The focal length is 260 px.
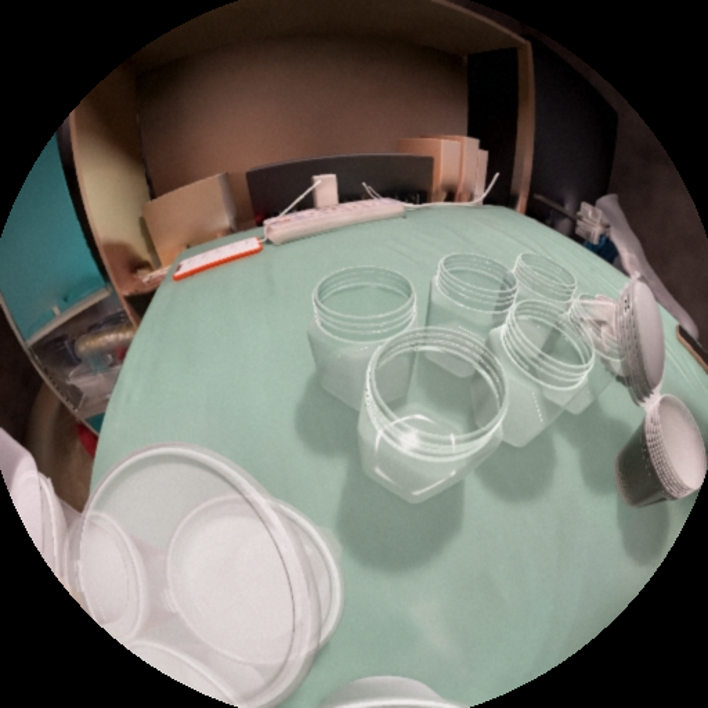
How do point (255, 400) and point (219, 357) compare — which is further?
point (219, 357)

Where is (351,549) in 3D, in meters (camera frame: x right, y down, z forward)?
(-0.001, 0.095, 0.099)

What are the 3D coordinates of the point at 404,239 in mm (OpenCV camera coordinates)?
(74, -168, 348)

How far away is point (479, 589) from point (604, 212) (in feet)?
3.027

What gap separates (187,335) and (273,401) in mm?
138

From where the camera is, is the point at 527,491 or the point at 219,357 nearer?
the point at 527,491

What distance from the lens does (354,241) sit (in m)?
0.349

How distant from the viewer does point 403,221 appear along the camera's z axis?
0.413m

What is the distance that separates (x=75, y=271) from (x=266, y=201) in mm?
439

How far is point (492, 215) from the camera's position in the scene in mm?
486

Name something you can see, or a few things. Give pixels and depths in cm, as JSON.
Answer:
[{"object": "clear jar", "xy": [414, 432], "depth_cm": 7.1}, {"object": "white power strip", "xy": [311, 221], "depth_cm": 36.5}]

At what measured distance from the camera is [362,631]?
68 millimetres

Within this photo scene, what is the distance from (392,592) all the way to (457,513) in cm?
5.2

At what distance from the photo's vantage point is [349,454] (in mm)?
137

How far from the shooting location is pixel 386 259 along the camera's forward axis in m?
0.301

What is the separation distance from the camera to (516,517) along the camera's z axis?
0.099m

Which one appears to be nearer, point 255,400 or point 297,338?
point 255,400

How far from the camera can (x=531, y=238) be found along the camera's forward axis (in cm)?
38.5
